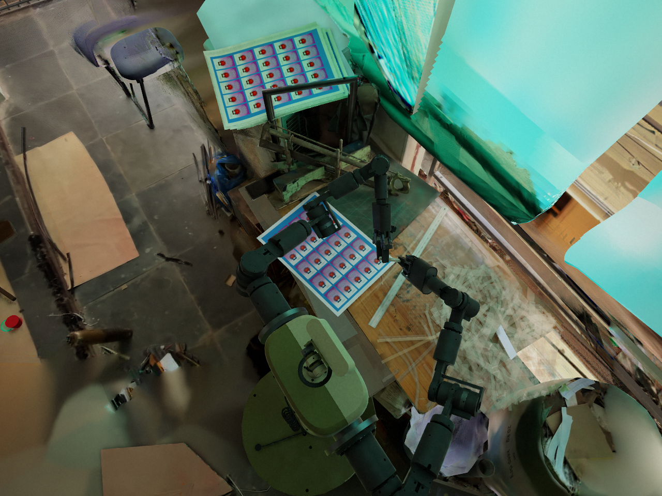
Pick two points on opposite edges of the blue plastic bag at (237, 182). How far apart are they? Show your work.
Physical span ≈ 20.4 cm
Edges: (219, 191), (249, 177)
Span in the image = √((249 - 219)² + (191 - 177)²) = 33 px
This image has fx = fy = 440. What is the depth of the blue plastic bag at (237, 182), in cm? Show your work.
Depth = focal length × physical span / span in the image = 440 × 20.4 / 33 = 272.0 cm
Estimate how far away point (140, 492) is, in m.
2.083
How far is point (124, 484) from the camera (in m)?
2.097
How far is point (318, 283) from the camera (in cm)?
175.3
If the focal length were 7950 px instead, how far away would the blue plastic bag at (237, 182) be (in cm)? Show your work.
Depth = focal length × physical span / span in the image = 7950 × 20.4 / 33 = 4914.5 cm
